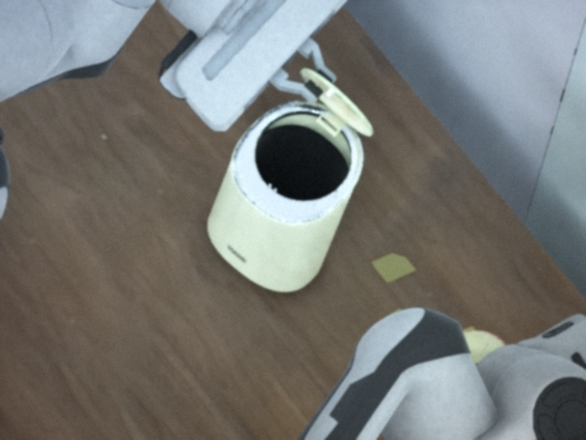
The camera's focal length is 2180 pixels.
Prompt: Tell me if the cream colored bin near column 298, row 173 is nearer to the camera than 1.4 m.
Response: Nope

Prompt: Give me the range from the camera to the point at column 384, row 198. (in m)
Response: 2.30

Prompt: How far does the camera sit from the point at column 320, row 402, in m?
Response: 2.24

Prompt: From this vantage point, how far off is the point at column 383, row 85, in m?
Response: 2.34

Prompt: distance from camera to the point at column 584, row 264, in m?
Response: 2.44

